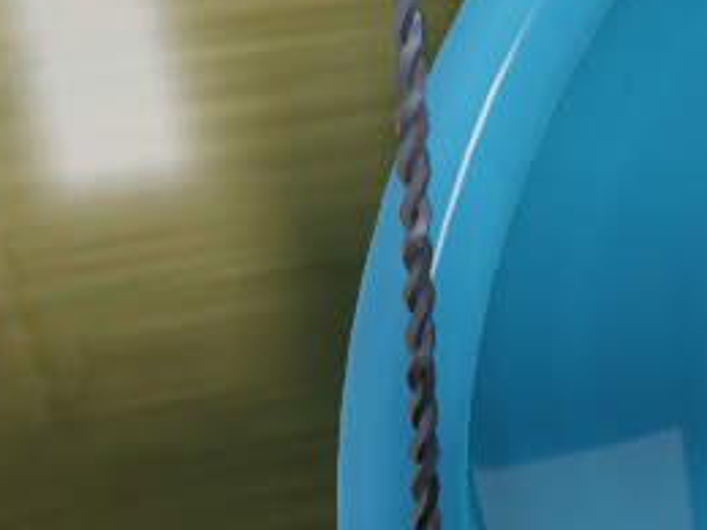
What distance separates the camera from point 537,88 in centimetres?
13.6

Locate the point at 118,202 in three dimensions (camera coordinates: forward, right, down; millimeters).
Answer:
(220, -41, -11)

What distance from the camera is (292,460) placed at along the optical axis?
0.766ft

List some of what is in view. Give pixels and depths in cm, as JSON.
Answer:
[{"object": "tube brush", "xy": [411, 178], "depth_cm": 7.3}]

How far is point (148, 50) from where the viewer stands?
0.706ft

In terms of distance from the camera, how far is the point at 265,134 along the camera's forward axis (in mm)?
220

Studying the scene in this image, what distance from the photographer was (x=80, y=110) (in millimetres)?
216

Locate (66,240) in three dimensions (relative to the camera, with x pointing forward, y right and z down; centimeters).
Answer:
(22.1, -5.0, -0.4)

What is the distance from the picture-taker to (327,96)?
0.220 m

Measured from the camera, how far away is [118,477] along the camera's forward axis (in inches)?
9.07

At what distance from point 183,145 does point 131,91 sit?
13 millimetres

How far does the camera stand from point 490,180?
13.7cm

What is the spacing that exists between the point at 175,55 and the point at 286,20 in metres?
0.020
